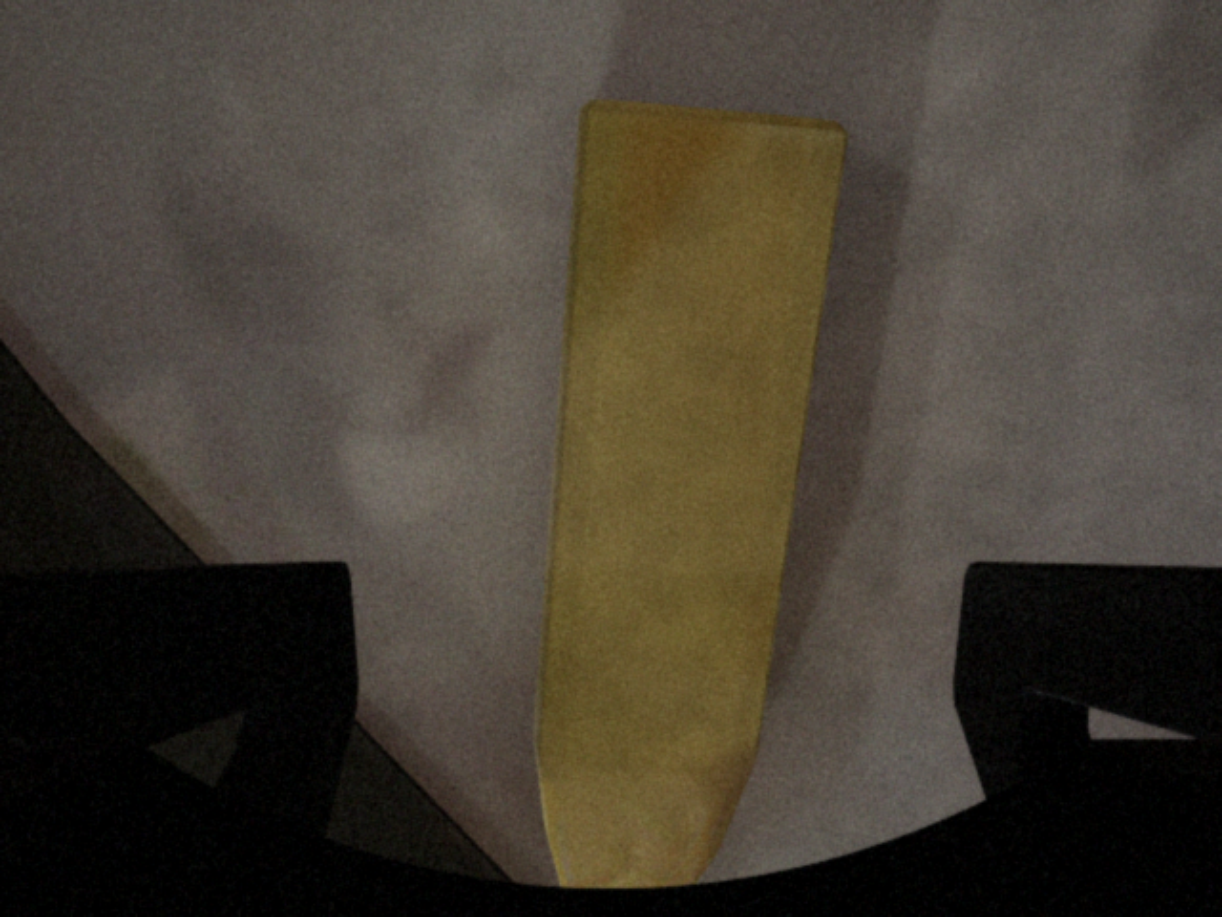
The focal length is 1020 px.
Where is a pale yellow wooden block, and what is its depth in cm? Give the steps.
Location: (671, 191)
Edge pixels: (552, 490), (794, 510)
Apparent size = √((794 - 552)² + (510 - 490)²) = 243 px
True size ≈ 2.6 cm
Distance = focal length × true size / apparent size = 1020 × 2.6 / 243 = 10.9 cm
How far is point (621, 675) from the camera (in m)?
0.114
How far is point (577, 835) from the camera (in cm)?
12.4
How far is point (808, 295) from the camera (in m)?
0.103
